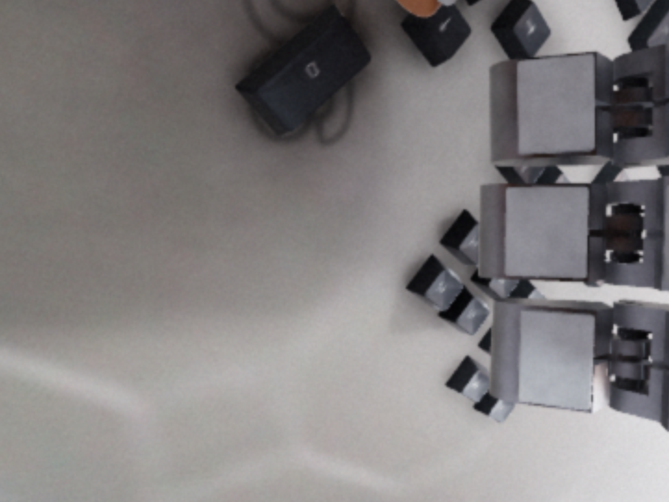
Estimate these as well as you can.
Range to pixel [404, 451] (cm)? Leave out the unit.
20.0

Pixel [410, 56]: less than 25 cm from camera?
yes

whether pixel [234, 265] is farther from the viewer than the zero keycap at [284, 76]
yes

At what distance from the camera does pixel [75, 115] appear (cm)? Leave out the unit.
11.8

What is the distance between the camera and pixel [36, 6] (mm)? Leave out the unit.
109

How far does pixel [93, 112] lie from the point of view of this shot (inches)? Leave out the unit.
4.7

